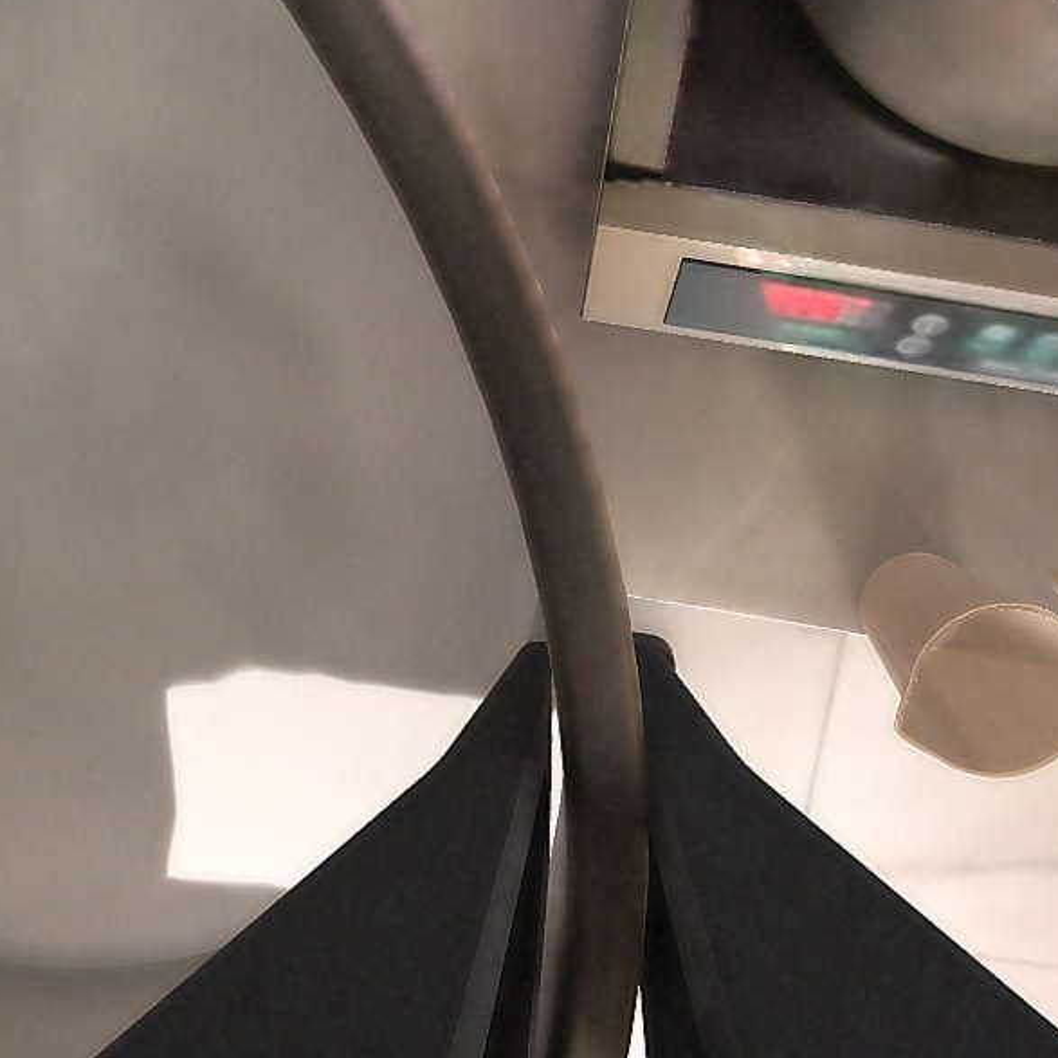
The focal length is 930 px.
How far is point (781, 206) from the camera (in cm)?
42.4
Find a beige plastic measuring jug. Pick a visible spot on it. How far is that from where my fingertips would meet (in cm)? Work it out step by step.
Where the fingertips would meet: pixel (589, 682), depth ≈ 11.5 cm
Beige plastic measuring jug: pixel (932, 633), depth ≈ 45.9 cm
Ahead = object depth − fingertip depth = 45.9 − 11.5 = 34.4 cm
Right of the fingertips ≈ 17.9 cm
Down from the fingertips ≈ 5.5 cm
Distance = √(ahead² + right² + down²) = √(34.4² + 17.9² + 5.5²) = 39.2 cm
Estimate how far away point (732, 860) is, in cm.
6.3
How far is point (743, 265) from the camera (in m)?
0.438
